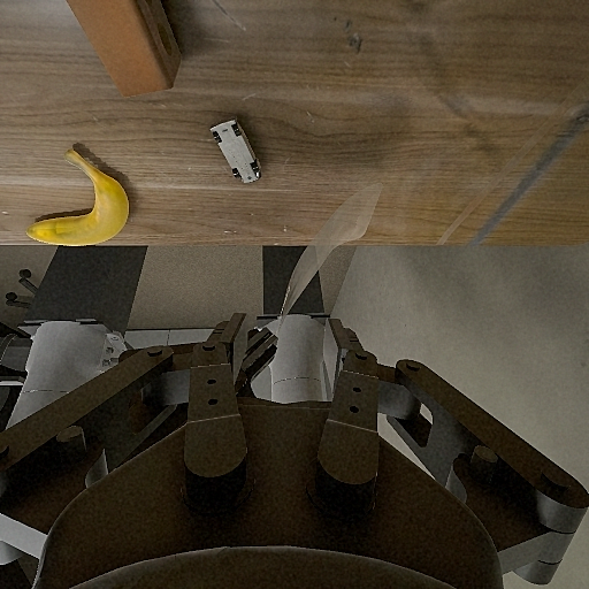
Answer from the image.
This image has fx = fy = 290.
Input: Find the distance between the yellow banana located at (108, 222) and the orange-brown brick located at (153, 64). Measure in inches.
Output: 8.0 inches.
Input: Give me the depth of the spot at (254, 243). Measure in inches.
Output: 17.6 inches.
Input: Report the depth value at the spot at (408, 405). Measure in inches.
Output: 4.2 inches.
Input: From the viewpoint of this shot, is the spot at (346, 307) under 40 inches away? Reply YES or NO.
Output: NO.
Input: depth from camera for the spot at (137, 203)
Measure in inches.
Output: 14.5 inches.
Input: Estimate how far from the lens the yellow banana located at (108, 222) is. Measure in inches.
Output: 13.6 inches.
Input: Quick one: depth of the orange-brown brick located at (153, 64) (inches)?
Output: 8.0 inches.
